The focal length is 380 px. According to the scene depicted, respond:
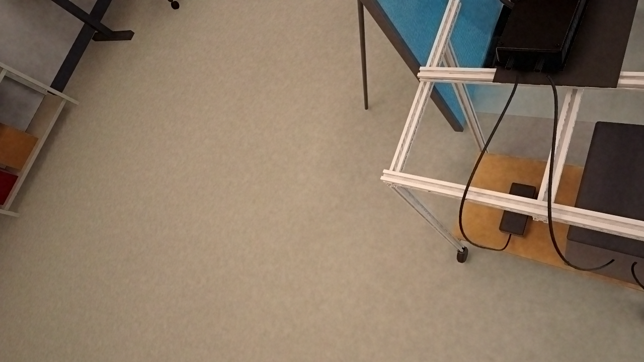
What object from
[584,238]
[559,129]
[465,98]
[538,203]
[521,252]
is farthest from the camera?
[521,252]

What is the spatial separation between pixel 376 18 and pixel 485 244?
2.215 ft

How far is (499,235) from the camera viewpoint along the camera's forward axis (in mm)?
1045

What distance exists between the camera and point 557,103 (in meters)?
0.544

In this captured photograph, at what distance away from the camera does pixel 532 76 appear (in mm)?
588

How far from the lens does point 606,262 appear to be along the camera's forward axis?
2.503 feet

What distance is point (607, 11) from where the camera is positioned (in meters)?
0.565

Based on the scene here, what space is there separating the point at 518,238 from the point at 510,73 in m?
0.573

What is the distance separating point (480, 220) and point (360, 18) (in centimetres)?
66.5

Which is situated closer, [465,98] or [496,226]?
[465,98]

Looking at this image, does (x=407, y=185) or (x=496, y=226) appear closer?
(x=407, y=185)

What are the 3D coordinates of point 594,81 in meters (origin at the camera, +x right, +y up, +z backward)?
(0.390, 0.143, -0.541)

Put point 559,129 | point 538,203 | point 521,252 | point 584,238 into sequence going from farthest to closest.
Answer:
1. point 521,252
2. point 584,238
3. point 559,129
4. point 538,203

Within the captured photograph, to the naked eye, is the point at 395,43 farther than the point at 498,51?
Yes

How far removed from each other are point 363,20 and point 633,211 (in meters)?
0.776

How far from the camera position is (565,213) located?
0.513 metres

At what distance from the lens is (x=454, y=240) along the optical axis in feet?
3.558

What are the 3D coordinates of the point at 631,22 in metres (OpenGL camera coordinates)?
(0.445, 0.228, -0.543)

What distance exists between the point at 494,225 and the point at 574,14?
0.650m

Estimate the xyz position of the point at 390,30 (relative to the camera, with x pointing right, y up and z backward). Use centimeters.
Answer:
(17.6, 38.5, -96.9)

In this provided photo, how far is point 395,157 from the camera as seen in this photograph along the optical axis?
690 mm

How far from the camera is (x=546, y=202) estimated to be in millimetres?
523

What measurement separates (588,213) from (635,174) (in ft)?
0.983
